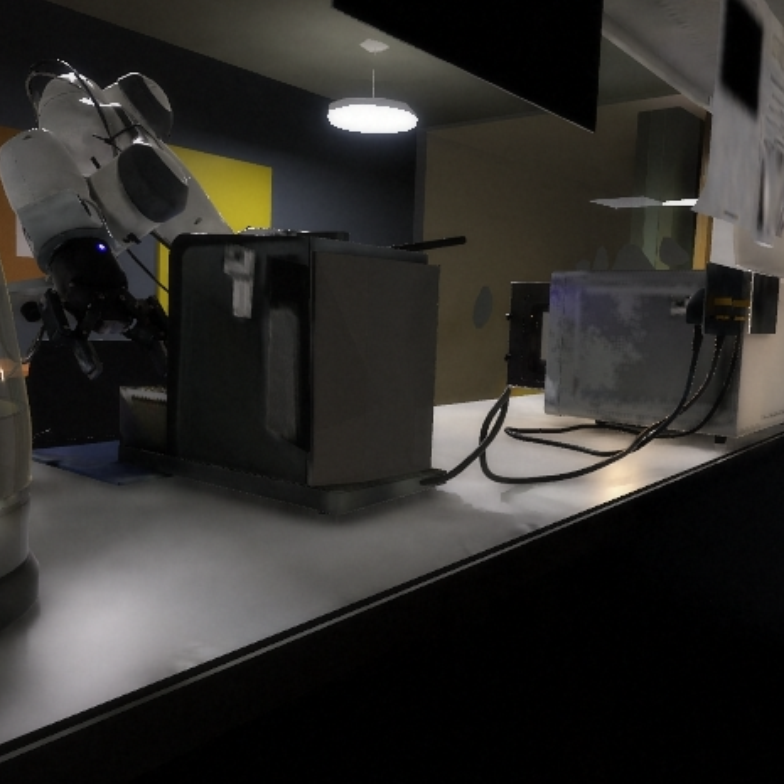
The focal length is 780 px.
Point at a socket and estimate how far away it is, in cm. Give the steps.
Position in the image: (724, 282)
Edge pixels: (719, 335), (725, 266)
Size in pixels = √((725 − 719)² + (335 − 266)²) = 69 px
Physical size ≈ 8.5 cm
Depth = focal length × physical size ÷ size in pixels = 780 × 8.5 ÷ 69 = 96.1 cm
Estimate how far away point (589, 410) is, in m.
1.239
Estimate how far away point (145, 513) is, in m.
0.653
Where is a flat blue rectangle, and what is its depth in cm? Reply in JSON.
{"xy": [115, 471], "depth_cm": 78.2}
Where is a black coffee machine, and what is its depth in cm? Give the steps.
Position in the image: (334, 408)
Edge pixels: (280, 500), (292, 229)
Size in pixels = √((292 − 280)² + (500 − 229)²) = 271 px
Physical size ≈ 23.3 cm
Depth = focal length × physical size ÷ size in pixels = 780 × 23.3 ÷ 271 = 67.1 cm
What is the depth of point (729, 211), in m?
0.962
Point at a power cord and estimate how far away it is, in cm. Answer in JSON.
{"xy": [504, 395], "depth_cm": 77.9}
